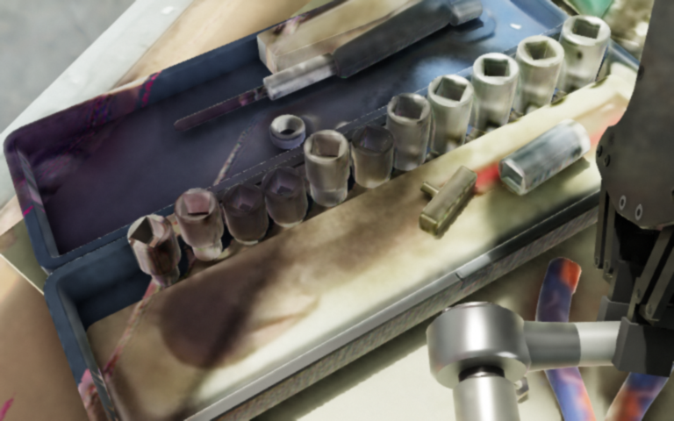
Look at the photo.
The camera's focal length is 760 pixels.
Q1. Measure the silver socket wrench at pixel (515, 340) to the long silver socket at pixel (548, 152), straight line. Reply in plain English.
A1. Best guess: 14.6 cm.

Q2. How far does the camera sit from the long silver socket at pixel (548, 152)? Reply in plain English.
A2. Estimated at 37.4 cm.

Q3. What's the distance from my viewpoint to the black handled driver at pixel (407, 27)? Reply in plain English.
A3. The black handled driver at pixel (407, 27) sits about 45.3 cm away.

